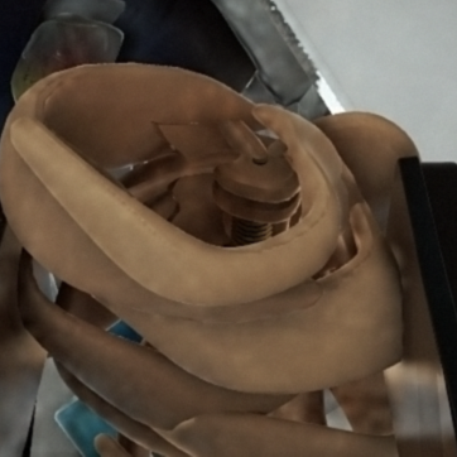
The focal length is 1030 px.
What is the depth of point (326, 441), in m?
0.10
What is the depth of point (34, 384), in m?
0.10
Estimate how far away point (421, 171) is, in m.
0.09
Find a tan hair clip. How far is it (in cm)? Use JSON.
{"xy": [183, 240], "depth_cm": 7.2}
